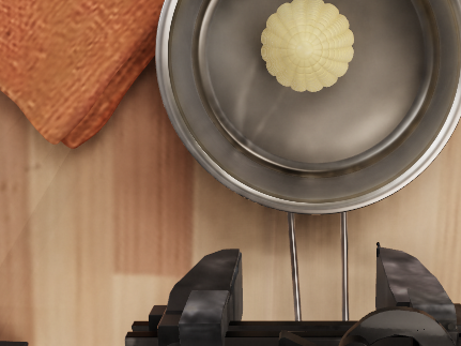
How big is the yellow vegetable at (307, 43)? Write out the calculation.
Real size ≈ 3.0 cm
Edge pixels: (307, 0), (307, 89)
Apparent size = 89 - 0 = 89 px
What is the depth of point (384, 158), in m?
0.22
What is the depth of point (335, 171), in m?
0.22
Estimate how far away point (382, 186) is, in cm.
19.7
